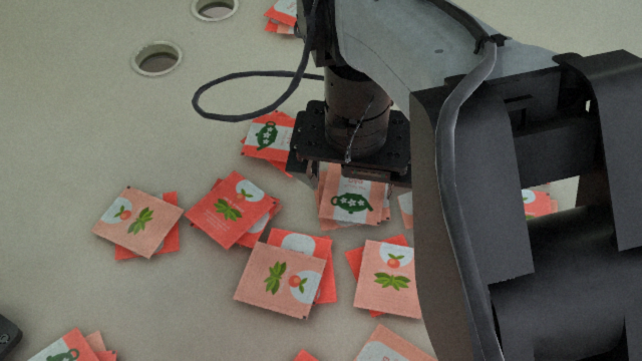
The spot at pixel <583, 151> closer than 20 centimetres to the lens? Return a boolean.

false

How far does the camera sit from the grommet ring @ <162, 50>? Answer in centimetres.

82.2 centimetres

Tell me the distance from the camera to the red tea packet @ <172, 241>. Answer in centimetres.

63.3 centimetres

Check the photo: how much farther is the spot at pixel <295, 241> than the spot at pixel <370, 18>? Answer in centimetres.

27.7 centimetres

Compare the spot at pixel <361, 57> with the spot at pixel <341, 159>: which one is closer to the camera?

the spot at pixel <361, 57>

Is the gap between the camera and the pink tea packet @ <145, 230> smaller than 26 centimetres? Return a boolean.

false

What's the camera depth reading for the spot at pixel <260, 256>? Answer in centimetres.

60.8 centimetres

